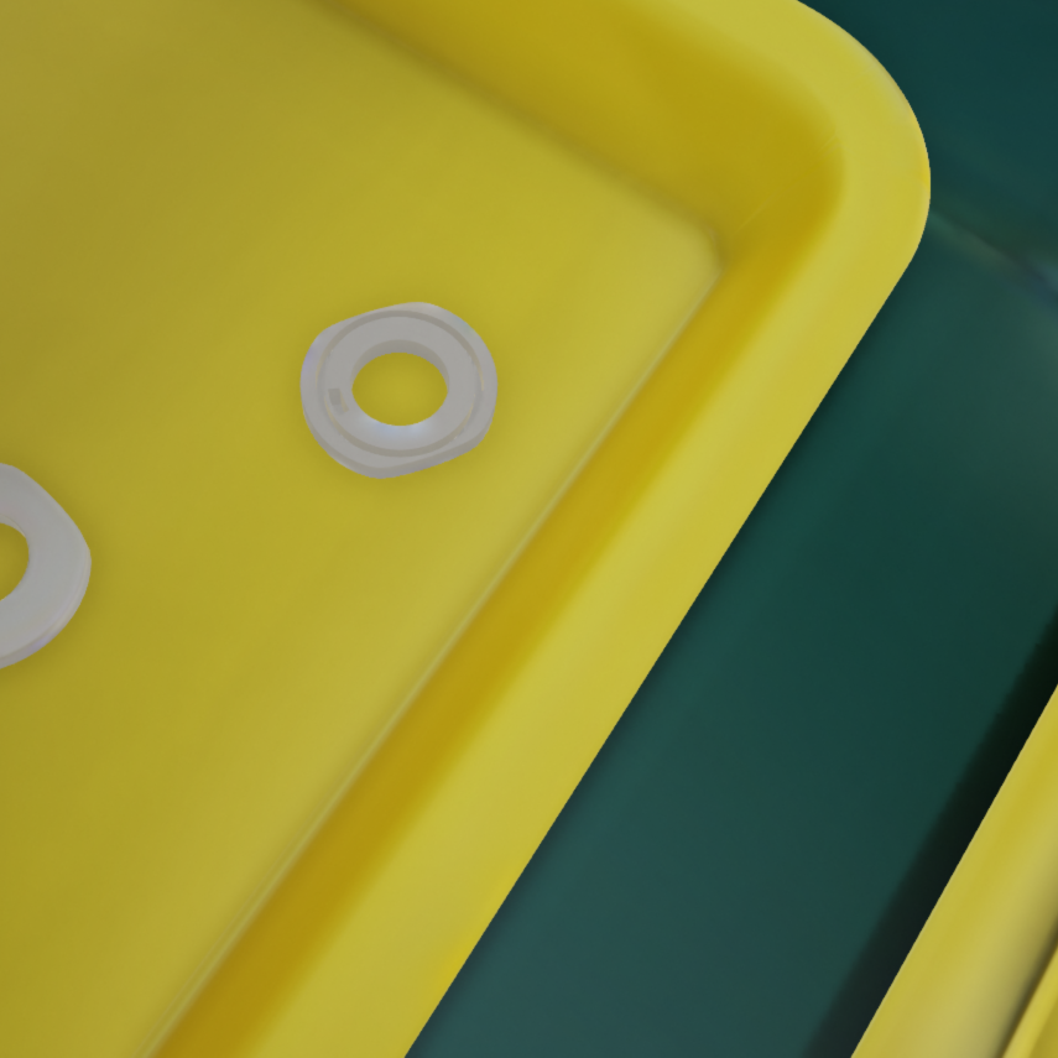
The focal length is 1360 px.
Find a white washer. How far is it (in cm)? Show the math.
Location: (48, 592)
Endpoints: (31, 478), (31, 654)
Span in pixels = 654 - 478 = 176 px
Physical span ≈ 2.3 cm
Distance from the camera = focal length * physical span / span in pixels = 1360 * 2.3 / 176 = 17.8 cm
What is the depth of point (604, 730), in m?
0.146
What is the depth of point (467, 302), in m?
0.200
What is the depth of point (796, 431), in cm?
16.7
